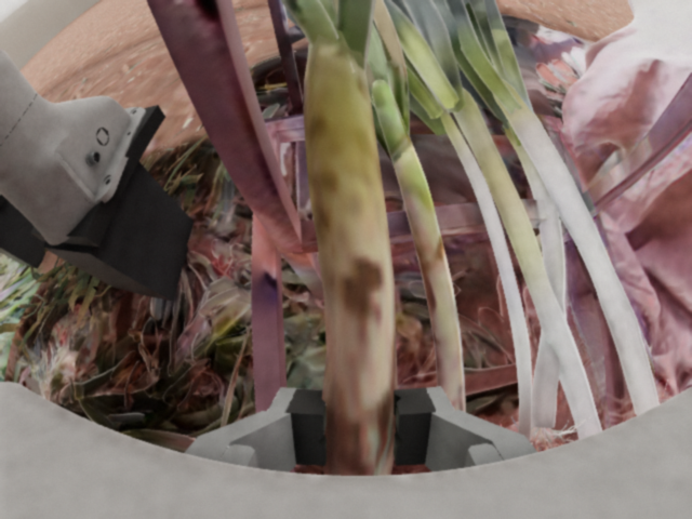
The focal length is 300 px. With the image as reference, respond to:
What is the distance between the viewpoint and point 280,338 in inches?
8.67

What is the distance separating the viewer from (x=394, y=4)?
0.280 meters

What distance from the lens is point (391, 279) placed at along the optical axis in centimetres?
8.7

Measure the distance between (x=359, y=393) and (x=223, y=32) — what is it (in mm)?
112

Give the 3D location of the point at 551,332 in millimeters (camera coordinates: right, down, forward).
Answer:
(160, 57, 192)

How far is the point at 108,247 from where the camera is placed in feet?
0.941

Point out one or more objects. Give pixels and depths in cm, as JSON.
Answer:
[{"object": "rack", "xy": [245, 155], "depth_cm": 12.5}, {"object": "long green onion", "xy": [433, 54], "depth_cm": 24.0}]

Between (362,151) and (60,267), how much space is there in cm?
76.3

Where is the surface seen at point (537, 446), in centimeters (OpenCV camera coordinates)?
(13.7, 13.3, 15.5)

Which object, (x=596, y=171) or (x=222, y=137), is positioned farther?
(x=596, y=171)

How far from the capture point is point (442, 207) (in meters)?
0.238

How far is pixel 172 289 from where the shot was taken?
42.4 centimetres

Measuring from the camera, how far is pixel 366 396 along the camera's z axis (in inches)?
2.84

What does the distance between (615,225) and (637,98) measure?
5.88 inches

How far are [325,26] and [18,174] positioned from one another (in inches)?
12.81

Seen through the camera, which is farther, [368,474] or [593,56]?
[593,56]

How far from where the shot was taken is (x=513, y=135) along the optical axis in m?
0.256

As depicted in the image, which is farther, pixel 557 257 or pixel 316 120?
pixel 557 257
